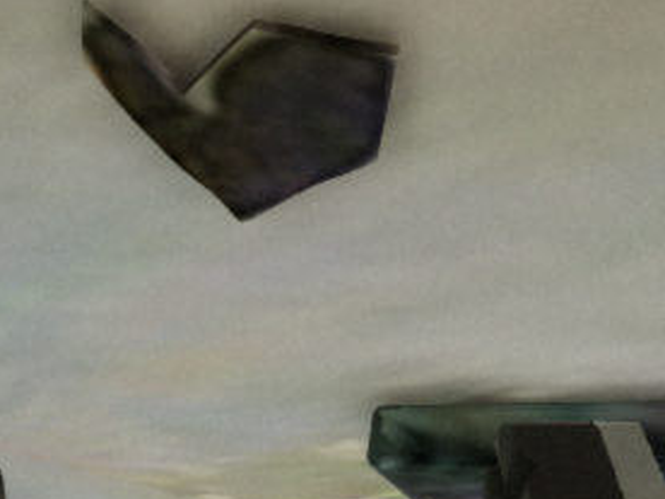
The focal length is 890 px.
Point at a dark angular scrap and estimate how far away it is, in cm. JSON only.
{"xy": [268, 138], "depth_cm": 14.9}
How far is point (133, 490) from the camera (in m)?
0.401
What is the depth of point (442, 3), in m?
0.121
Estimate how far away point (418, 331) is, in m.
0.208
